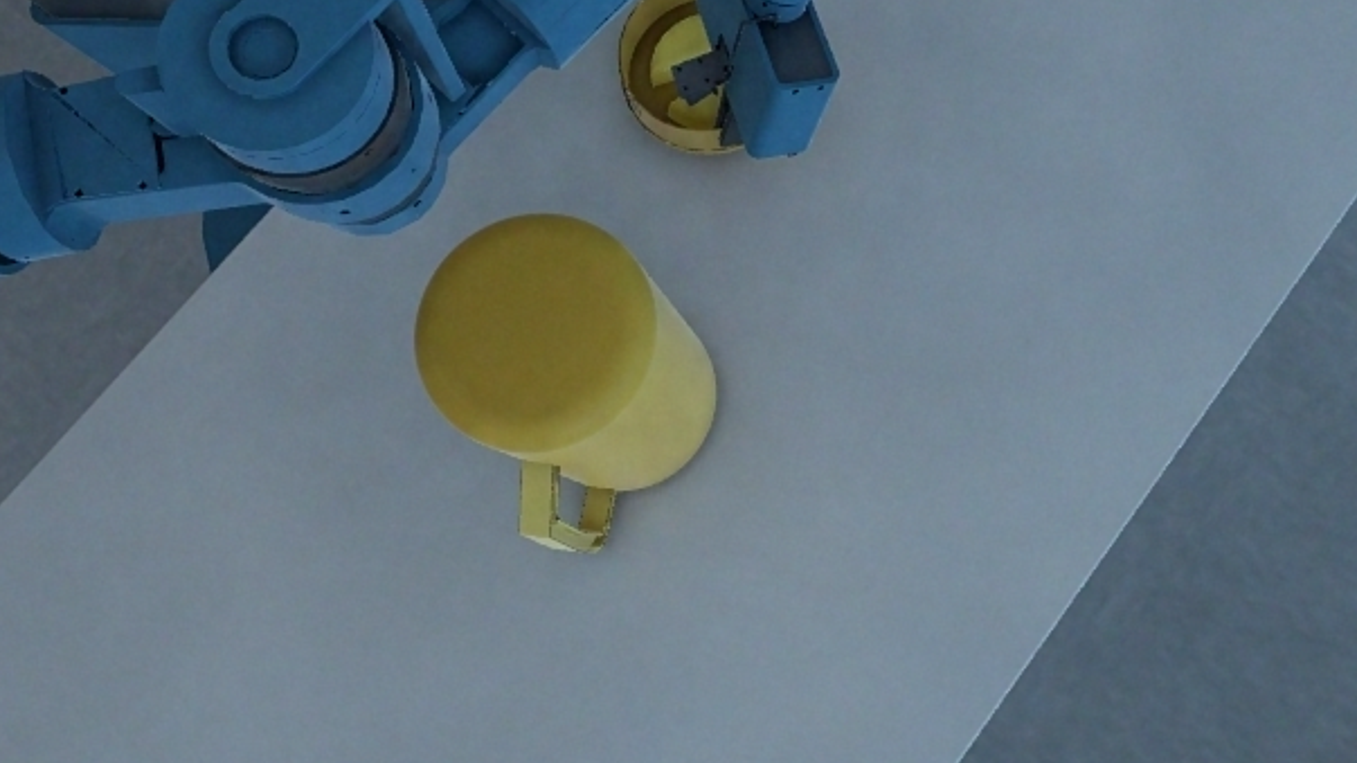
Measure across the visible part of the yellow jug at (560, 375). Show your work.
Real span ~ 14.2 cm
Edge pixels: (470, 436), (670, 302)
Apparent span = sqrt((670 - 470)**2 + (436 - 302)**2) = 241 px
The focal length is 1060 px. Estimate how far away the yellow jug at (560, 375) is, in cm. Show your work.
Depth = focal length * real span / apparent span = 1060 * 14.2 / 241 = 62.5 cm
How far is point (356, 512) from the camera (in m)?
0.820
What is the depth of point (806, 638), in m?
0.775
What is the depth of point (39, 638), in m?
0.811
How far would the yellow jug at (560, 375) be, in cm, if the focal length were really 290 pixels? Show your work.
Depth = focal length * real span / apparent span = 290 * 14.2 / 241 = 17.1 cm
